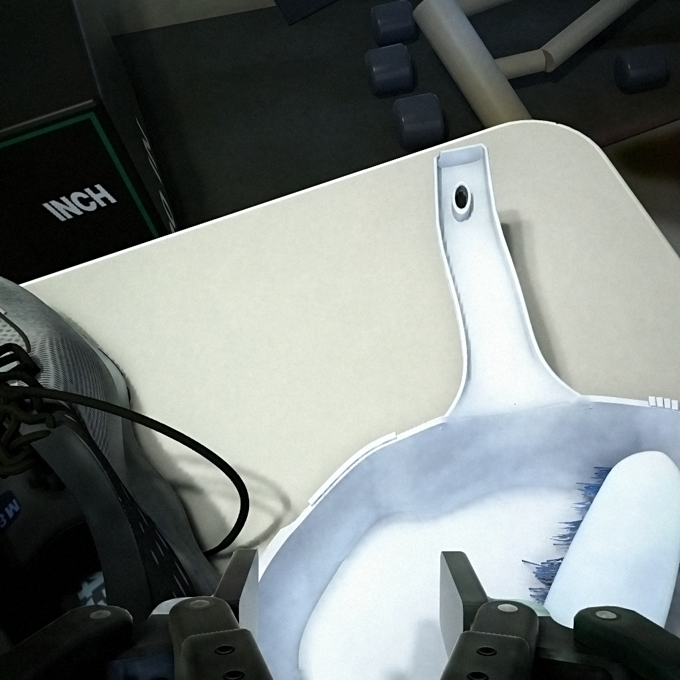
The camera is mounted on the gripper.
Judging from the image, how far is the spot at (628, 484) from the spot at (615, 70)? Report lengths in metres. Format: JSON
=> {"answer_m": 1.529}
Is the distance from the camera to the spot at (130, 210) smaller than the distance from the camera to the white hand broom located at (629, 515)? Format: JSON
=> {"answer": false}
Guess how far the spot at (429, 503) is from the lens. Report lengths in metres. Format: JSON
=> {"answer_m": 0.346}
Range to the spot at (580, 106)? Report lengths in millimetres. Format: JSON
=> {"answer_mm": 1605}
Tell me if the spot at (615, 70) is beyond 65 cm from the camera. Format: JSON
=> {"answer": true}
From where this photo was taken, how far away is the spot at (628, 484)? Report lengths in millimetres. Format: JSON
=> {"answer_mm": 281}
